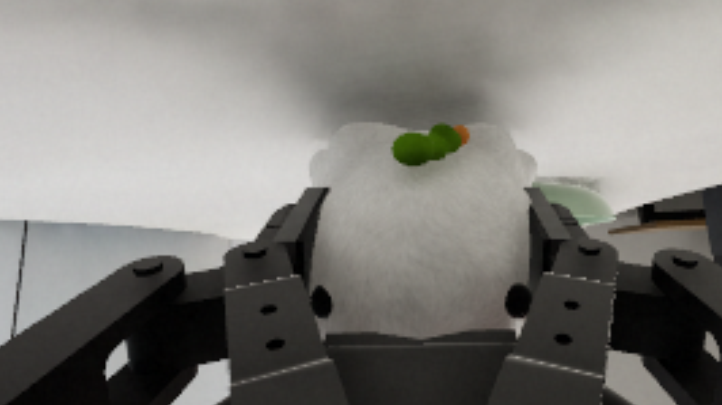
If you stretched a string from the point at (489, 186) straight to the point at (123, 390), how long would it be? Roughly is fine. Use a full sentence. The distance from the point at (489, 186) to the point at (123, 390) is 3 inches.
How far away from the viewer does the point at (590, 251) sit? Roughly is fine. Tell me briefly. The point at (590, 251) sits 4 inches from the camera.
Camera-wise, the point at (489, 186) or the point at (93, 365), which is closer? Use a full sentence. In the depth comparison of the point at (489, 186) and the point at (93, 365), the closer one is the point at (93, 365).
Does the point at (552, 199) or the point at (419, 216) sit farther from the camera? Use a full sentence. Given the point at (552, 199) and the point at (419, 216), the farther one from the lens is the point at (552, 199).
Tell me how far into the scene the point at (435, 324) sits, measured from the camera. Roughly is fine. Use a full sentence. Measured from the camera, the point at (435, 324) is 4 inches away.
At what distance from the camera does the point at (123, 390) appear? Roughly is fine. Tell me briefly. The point at (123, 390) sits 4 inches from the camera.
